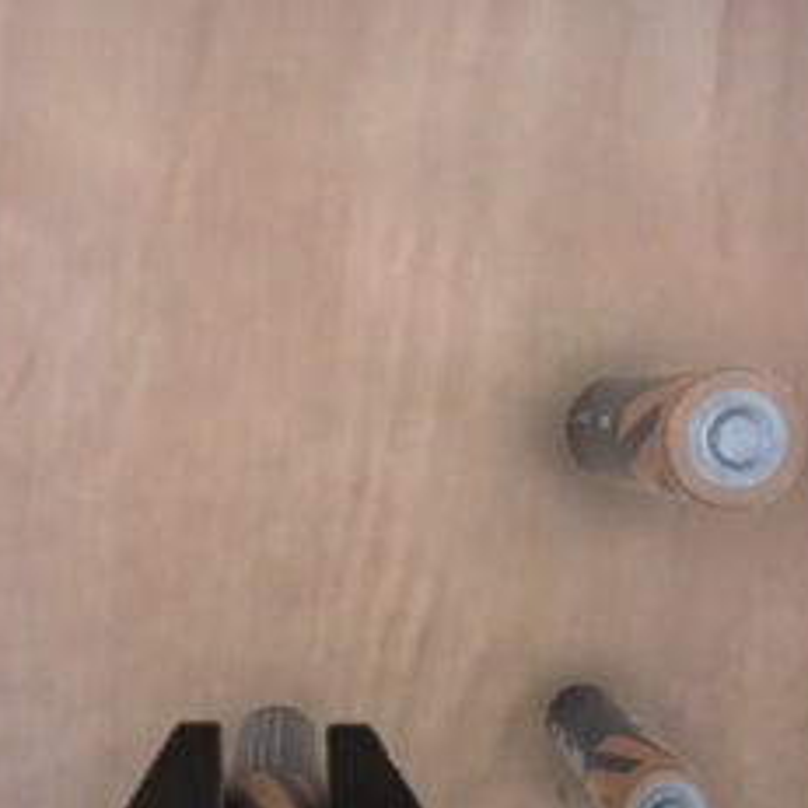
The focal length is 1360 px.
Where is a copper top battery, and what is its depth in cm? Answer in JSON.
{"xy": [732, 456], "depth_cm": 13.2}
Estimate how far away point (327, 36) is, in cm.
17.8
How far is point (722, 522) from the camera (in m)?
0.183
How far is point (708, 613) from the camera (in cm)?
18.4
